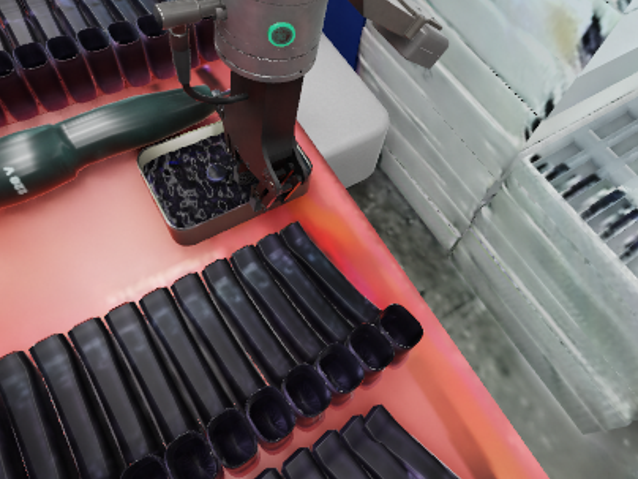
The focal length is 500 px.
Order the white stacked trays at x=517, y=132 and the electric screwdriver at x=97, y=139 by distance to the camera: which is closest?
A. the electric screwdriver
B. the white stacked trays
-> A. the electric screwdriver
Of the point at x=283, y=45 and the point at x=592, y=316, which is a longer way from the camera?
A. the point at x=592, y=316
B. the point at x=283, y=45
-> A. the point at x=592, y=316
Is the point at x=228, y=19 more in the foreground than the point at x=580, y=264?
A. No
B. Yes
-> B. Yes
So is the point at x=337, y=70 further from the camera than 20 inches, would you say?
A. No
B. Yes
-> B. Yes
